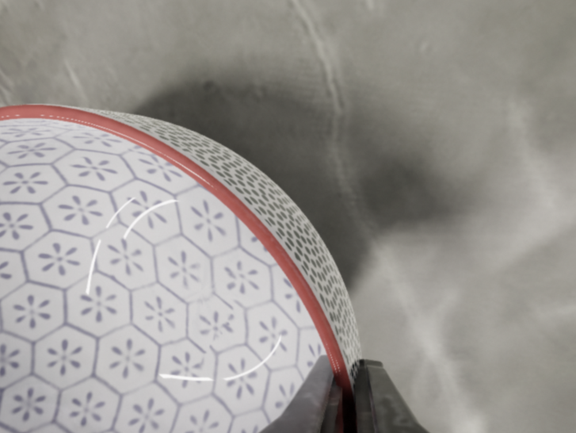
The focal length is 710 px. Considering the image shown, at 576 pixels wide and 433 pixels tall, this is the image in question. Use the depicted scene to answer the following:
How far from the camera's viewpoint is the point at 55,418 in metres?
0.195

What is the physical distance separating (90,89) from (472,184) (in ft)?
0.334

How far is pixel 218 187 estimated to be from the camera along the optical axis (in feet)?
0.393

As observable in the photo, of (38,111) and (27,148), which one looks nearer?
(38,111)

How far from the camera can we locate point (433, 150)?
0.520 ft

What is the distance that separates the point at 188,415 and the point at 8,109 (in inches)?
3.98

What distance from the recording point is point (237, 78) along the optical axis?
169 mm

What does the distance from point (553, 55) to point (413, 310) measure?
76 mm

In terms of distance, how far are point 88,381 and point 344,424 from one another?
0.325ft

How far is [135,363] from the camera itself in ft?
0.662

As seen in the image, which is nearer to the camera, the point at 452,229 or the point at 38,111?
the point at 38,111

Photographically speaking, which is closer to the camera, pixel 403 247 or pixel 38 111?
pixel 38 111

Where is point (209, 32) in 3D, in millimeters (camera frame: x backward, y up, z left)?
(-166, 43, 18)

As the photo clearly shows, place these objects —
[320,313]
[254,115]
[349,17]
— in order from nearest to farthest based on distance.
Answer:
[320,313], [349,17], [254,115]

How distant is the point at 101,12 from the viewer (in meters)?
0.175

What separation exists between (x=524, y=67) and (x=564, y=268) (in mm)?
50

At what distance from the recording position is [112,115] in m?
0.129

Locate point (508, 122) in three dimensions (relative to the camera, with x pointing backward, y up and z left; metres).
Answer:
(-0.148, 0.020, -0.047)

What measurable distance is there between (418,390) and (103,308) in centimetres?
9.2

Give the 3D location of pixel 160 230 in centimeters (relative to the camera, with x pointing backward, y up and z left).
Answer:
(-18.6, -0.4, 3.3)

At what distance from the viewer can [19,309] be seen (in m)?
0.193

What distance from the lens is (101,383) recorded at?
20.1 cm

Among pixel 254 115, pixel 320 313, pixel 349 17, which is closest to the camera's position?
pixel 320 313
